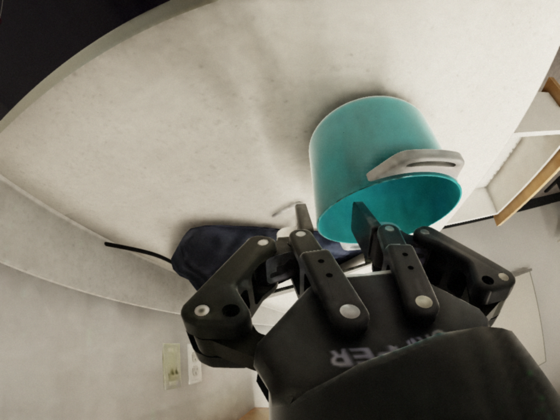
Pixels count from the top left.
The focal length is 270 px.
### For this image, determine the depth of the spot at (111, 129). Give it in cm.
18.7

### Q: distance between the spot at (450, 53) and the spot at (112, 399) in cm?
63.8

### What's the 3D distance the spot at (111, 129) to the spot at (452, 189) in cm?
28.0

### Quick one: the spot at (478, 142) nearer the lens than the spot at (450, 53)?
Nope.

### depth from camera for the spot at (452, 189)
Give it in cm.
17.6

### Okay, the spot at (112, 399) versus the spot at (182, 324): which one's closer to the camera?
spot at (112, 399)

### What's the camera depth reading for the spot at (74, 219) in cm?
32.1

